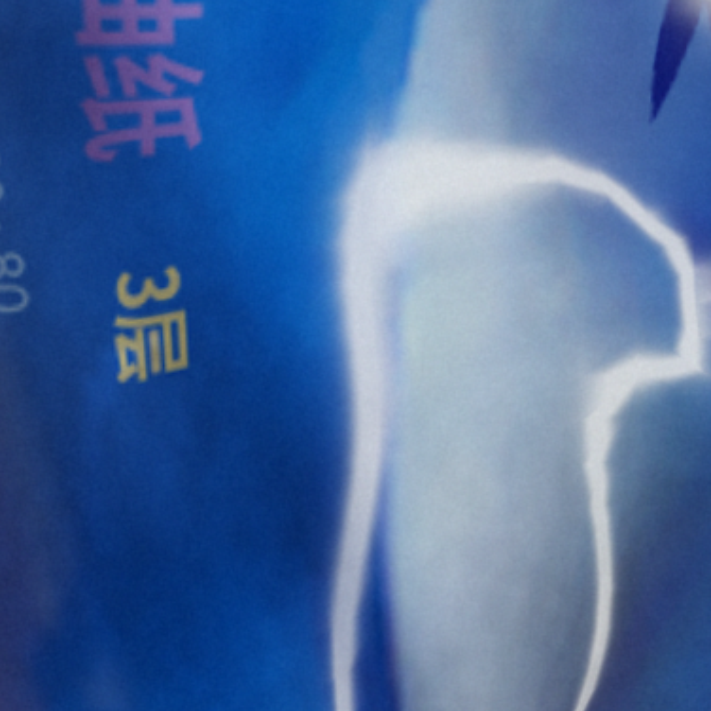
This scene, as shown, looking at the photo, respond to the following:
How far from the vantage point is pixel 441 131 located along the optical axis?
96mm

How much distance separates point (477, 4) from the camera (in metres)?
0.09

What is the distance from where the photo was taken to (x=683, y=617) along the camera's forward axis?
11.2 cm

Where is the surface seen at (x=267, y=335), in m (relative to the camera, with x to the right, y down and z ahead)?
(-0.007, -0.002, 0.097)

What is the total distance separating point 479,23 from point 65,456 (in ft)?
0.15

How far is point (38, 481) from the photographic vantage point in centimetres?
9.9

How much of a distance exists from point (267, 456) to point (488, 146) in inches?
1.18

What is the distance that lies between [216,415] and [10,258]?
19mm

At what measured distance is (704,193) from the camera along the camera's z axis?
0.10m

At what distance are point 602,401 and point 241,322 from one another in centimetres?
3.1

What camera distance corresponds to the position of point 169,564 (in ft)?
0.32

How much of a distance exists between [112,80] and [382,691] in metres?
0.05

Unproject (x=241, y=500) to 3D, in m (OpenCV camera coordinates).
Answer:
(-0.009, 0.011, 0.099)

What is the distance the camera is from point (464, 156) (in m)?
0.10

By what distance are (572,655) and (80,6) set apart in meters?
0.07

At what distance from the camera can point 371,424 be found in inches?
3.91

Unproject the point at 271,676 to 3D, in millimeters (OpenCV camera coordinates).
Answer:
(-7, 26, 100)

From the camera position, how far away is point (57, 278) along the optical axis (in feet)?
0.31
